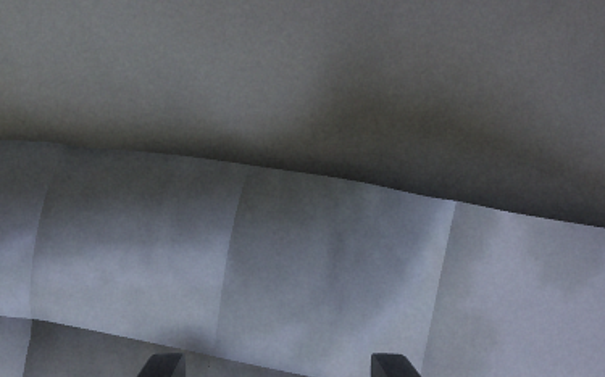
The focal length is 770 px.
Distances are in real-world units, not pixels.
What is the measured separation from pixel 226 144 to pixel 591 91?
0.095 meters

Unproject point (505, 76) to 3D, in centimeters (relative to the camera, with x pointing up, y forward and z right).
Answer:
(2.8, 19.9, 5.1)

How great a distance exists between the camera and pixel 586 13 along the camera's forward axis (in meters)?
0.195

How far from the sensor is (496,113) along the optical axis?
0.656 feet

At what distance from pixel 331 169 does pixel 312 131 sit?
0.012 metres

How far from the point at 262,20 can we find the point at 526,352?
0.111 metres

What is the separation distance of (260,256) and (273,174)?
0.022 metres

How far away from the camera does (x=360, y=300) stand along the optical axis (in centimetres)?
19.7

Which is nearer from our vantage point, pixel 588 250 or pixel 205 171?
pixel 588 250

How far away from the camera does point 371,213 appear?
19.5 cm

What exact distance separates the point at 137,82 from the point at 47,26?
0.034 meters

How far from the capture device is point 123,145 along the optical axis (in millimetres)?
222

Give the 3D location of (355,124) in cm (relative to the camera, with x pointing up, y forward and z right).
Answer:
(1.7, 20.7, 1.4)

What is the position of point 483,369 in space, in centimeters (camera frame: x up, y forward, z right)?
(-4.5, 19.4, 4.5)

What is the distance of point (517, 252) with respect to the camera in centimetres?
18.8

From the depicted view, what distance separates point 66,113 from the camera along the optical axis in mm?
225

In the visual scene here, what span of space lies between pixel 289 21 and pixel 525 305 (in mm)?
96

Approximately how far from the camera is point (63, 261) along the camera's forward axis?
210 millimetres

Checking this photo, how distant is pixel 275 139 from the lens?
0.212 m
